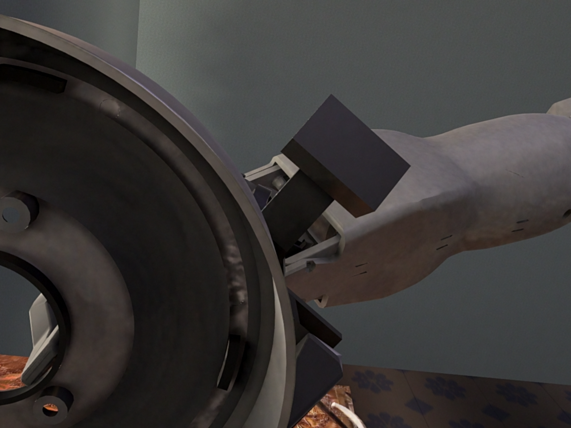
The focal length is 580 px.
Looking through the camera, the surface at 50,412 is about 15.8 cm away.
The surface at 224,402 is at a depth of 16.7 cm.
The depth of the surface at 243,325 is 16.0 cm.
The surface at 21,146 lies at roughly 14.0 cm from the camera.
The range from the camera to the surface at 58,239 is 14.4 cm.
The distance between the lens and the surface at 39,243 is 14.4 cm.
